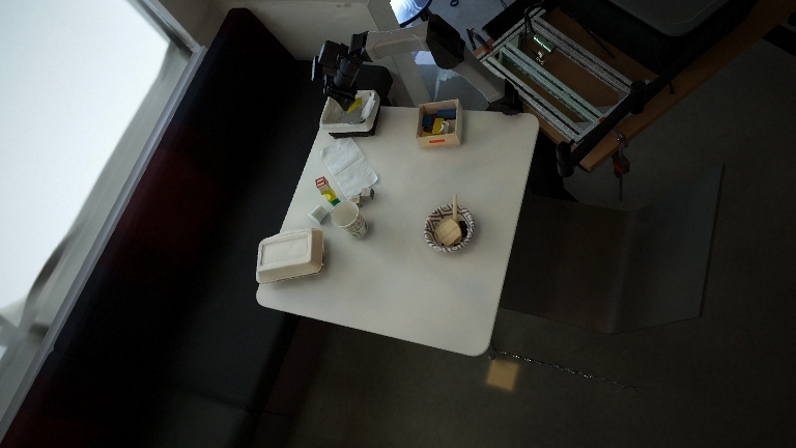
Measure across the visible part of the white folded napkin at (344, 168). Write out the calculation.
Physical size: about 12.3 cm
Endpoints: (333, 176), (364, 156)
Size in pixels = sqrt((364 - 333)^2 + (176 - 156)^2) = 37 px
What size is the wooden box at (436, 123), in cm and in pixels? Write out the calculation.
Physical size: about 14.4 cm
Endpoints: (416, 126), (462, 121)
Size in pixels = sqrt((462 - 416)^2 + (126 - 121)^2) = 46 px
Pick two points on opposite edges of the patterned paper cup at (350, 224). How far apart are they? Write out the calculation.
Physical size: about 12.3 cm
Endpoints: (339, 203), (357, 237)
Size in pixels = sqrt((357 - 339)^2 + (237 - 203)^2) = 38 px
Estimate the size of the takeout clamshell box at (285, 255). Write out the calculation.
Physical size: about 21.7 cm
Endpoints: (257, 261), (324, 248)
Size in pixels = sqrt((324 - 257)^2 + (261 - 248)^2) = 68 px
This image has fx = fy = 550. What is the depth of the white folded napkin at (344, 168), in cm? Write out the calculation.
Distance = focal length * physical size / size in pixels = 550 * 12.3 / 37 = 182.8 cm
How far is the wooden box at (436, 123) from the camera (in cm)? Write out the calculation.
Distance = focal length * physical size / size in pixels = 550 * 14.4 / 46 = 172.2 cm
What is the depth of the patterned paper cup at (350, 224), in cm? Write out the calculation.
Distance = focal length * physical size / size in pixels = 550 * 12.3 / 38 = 178.0 cm
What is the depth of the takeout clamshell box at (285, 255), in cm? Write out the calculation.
Distance = focal length * physical size / size in pixels = 550 * 21.7 / 68 = 175.5 cm
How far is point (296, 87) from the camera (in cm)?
243.8
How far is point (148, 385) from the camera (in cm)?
205.0
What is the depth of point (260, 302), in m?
1.727
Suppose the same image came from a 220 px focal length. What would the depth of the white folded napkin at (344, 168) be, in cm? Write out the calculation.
Distance = focal length * physical size / size in pixels = 220 * 12.3 / 37 = 73.1 cm
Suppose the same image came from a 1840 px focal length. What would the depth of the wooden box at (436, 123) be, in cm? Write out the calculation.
Distance = focal length * physical size / size in pixels = 1840 * 14.4 / 46 = 576.0 cm
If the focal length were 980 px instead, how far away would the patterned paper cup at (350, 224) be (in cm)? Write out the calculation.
Distance = focal length * physical size / size in pixels = 980 * 12.3 / 38 = 317.2 cm
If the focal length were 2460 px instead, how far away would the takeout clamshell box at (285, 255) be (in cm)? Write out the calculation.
Distance = focal length * physical size / size in pixels = 2460 * 21.7 / 68 = 785.0 cm
